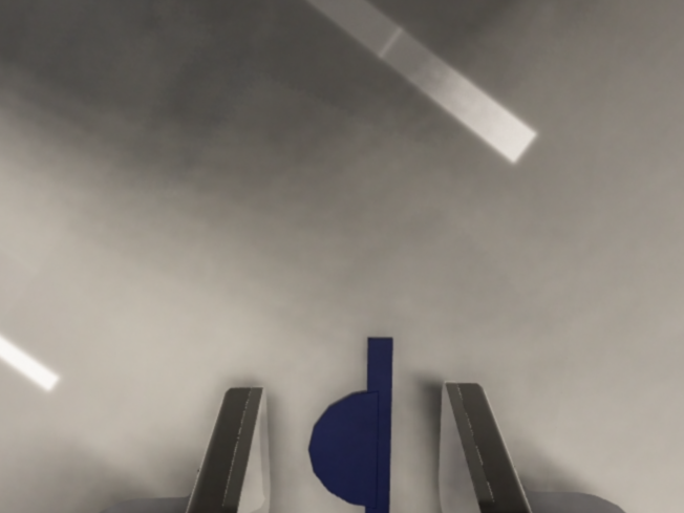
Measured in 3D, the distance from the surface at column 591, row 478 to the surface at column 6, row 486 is eleven centimetres.
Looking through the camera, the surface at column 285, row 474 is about fourteen centimetres away.
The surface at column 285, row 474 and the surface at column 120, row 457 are three centimetres apart.
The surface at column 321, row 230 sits thirteen centimetres from the camera.
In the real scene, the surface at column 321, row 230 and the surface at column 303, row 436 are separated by four centimetres, point to point.
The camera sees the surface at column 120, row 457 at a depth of fourteen centimetres.
